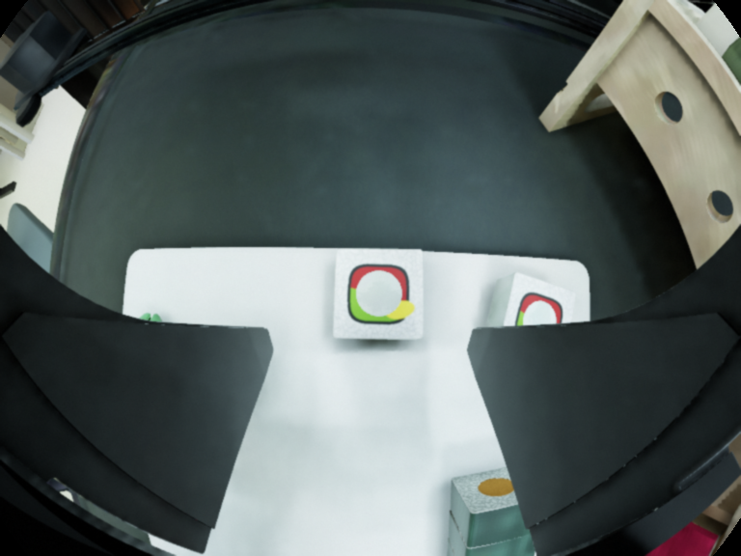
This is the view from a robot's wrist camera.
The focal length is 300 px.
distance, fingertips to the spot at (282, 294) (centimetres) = 5.7
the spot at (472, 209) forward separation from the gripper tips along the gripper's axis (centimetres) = 7.5
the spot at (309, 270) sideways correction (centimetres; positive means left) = 2.9
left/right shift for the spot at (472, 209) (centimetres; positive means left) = -5.6
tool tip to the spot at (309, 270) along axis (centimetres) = 4.5
